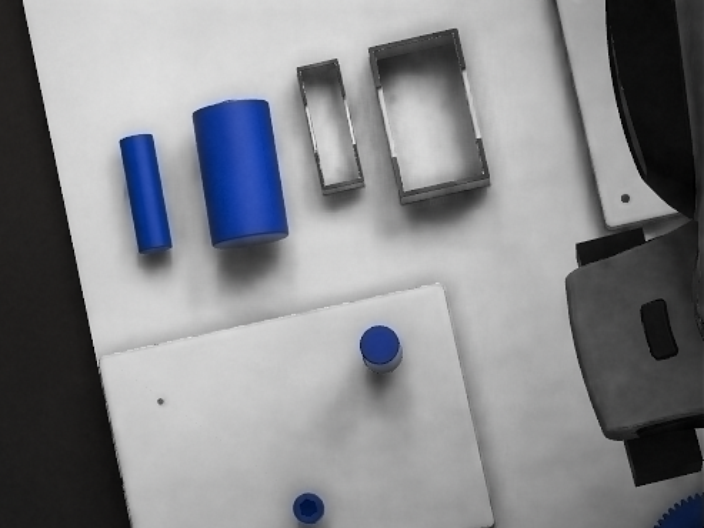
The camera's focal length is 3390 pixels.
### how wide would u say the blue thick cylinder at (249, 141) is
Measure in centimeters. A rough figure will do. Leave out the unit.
3

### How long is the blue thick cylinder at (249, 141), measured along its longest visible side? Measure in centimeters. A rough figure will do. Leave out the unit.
6

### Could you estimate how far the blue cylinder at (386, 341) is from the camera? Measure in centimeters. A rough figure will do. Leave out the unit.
140

